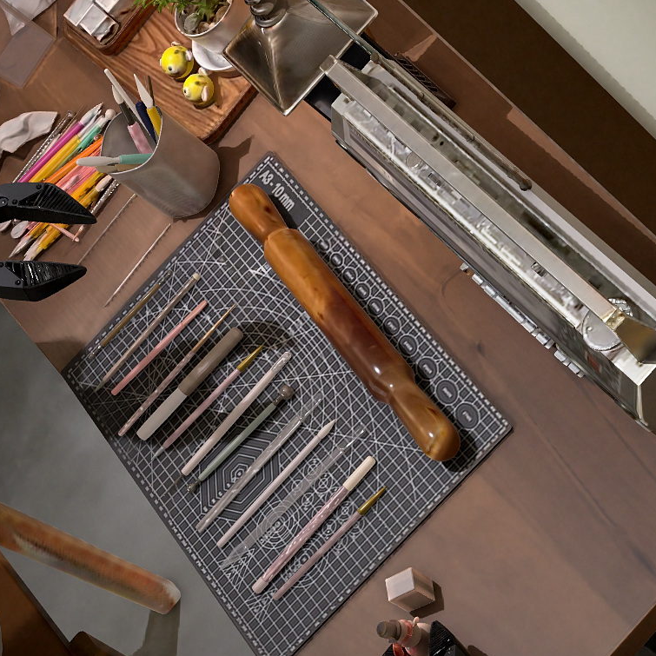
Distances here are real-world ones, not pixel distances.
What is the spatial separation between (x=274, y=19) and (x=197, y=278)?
0.316 metres

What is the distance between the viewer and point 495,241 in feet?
6.889

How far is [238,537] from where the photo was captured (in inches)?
91.39

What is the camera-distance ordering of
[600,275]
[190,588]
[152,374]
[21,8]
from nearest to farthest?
[600,275] → [152,374] → [21,8] → [190,588]

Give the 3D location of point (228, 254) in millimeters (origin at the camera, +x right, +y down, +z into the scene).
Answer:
(-94, -70, 2478)

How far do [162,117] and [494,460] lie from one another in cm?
51.0

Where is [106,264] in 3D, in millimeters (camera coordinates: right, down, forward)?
(-219, -63, 2575)

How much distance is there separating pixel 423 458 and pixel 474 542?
4.01 inches

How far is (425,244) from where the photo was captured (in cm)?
234.4

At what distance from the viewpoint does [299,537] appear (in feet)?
7.446

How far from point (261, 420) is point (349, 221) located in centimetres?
20.6

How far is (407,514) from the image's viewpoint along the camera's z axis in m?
2.223

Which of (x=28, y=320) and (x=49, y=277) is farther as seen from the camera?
(x=28, y=320)

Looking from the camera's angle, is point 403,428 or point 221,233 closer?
point 403,428

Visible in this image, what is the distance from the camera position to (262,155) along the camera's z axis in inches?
98.92

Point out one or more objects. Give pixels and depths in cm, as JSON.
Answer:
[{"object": "small shiny square block", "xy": [408, 593], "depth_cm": 215.5}, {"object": "grey boombox radio", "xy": [562, 255], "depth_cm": 205.4}, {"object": "small snowman figurine", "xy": [408, 633], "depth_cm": 208.6}, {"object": "wooden rolling pin", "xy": [411, 402], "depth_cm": 222.5}]

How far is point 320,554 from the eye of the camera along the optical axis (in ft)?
7.394

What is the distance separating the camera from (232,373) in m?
2.402
